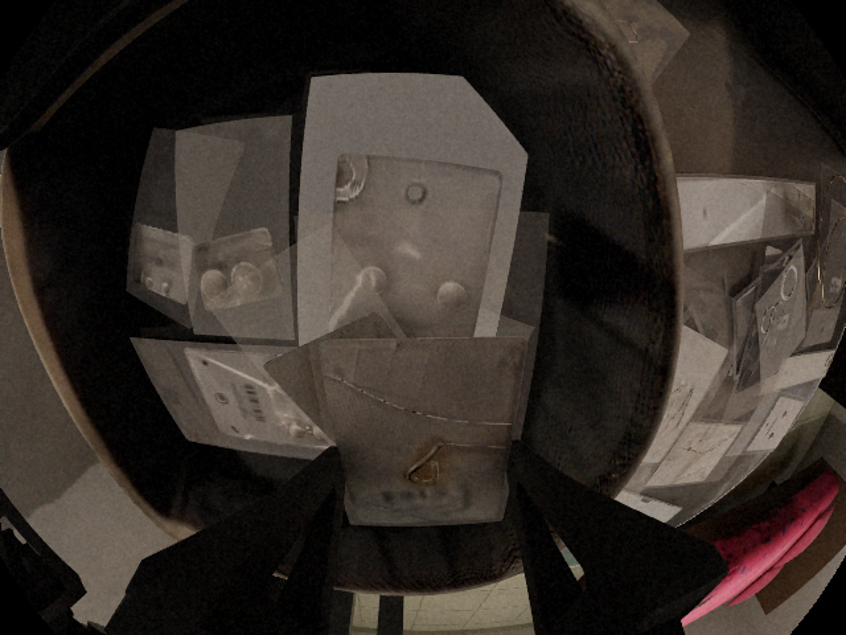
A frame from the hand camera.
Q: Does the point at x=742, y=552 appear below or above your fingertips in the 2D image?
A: Below
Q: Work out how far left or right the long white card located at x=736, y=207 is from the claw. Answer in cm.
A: Right by 15.5 cm
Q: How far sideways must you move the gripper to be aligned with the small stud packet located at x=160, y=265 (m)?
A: Left by 0.116 m
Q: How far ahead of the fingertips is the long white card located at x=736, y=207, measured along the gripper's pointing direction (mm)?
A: About 36 mm
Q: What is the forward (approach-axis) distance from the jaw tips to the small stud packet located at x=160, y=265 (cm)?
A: About 3.5 cm
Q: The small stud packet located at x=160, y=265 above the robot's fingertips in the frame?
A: Yes
